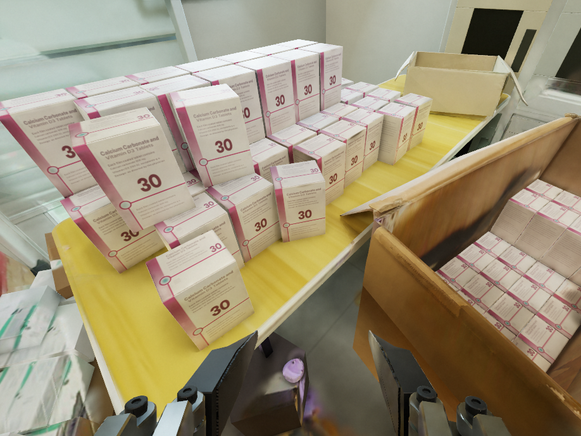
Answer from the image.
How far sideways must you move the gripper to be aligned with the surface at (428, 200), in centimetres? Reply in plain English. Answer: 14.8 centimetres right, more or less.
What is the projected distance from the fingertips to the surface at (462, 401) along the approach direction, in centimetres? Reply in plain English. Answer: About 10.7 centimetres.
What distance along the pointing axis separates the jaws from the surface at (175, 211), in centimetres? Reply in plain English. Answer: The surface at (175, 211): 12.5 centimetres.
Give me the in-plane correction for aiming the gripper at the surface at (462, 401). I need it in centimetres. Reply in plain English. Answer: 14.1 centimetres right and 11.7 centimetres down should do it.
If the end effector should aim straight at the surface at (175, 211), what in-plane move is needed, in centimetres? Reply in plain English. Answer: Adjust 14.5 centimetres left and 6.7 centimetres up.
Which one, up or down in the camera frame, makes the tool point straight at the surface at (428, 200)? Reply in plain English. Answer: Up, in the image.
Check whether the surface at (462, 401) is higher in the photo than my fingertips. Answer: No.
